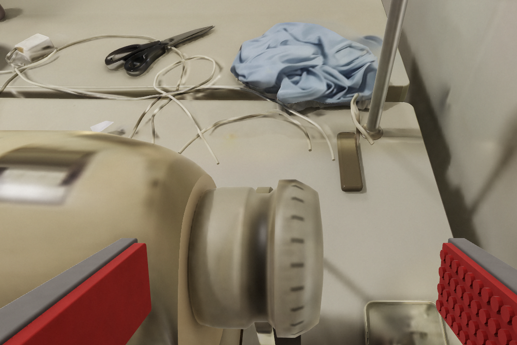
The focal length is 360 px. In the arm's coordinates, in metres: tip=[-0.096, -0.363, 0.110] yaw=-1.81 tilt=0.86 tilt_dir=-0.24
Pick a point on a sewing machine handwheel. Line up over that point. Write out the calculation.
Sewing machine handwheel: pixel (282, 251)
Spot straight below the gripper: (293, 315)
Error right in the picture ≈ -0.005 m
Error up in the picture ≈ 0.020 m
Picture right, in the arm's axes = (cos(yaw), sin(yaw)) = (cos(-1.81), sin(-1.81)) = (-0.237, -0.972)
Picture up, in the arm's axes = (-sin(yaw), cos(yaw)) = (0.972, -0.237)
Move = error right × picture right + error up × picture up = -0.005 × (-0.237, -0.972) + 0.020 × (0.972, -0.237) = (0.021, 0.000) m
Target = tip + move = (-0.096, -0.363) + (0.021, 0.000) = (-0.075, -0.363) m
Length of the move = √(0.021² + 0.000²) = 0.021 m
Lined up before the move (within 0.02 m)? 0.021 ≥ 0.02, so no
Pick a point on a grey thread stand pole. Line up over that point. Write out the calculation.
Grey thread stand pole: pixel (391, 36)
Spot straight below the gripper: (293, 315)
Error right in the picture ≈ 0.103 m
Error up in the picture ≈ 0.310 m
Picture right, in the arm's axes = (cos(yaw), sin(yaw)) = (cos(-1.81), sin(-1.81)) = (-0.237, -0.972)
Picture up, in the arm's axes = (-sin(yaw), cos(yaw)) = (0.972, -0.237)
Move = error right × picture right + error up × picture up = 0.103 × (-0.237, -0.972) + 0.310 × (0.972, -0.237) = (0.277, -0.174) m
Target = tip + move = (-0.096, -0.363) + (0.277, -0.174) = (0.181, -0.537) m
Length of the move = √(0.277² + (-0.174)²) = 0.327 m
Lined up before the move (within 0.02 m)? 0.327 ≥ 0.02, so no
